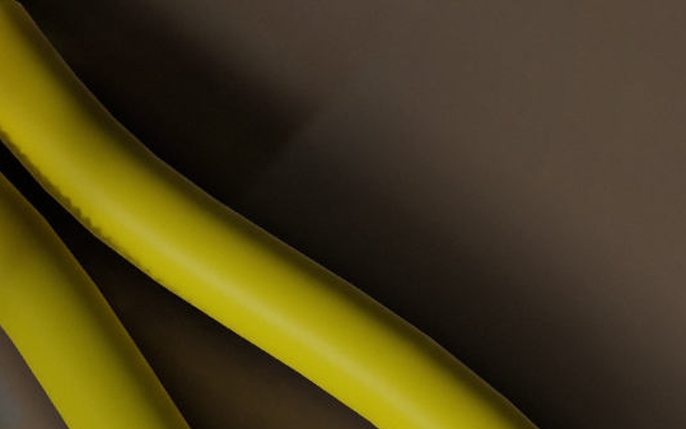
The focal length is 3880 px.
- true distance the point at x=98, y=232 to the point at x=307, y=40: 0.052 m
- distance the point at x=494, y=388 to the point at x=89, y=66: 0.085 m
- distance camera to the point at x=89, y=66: 0.619 m
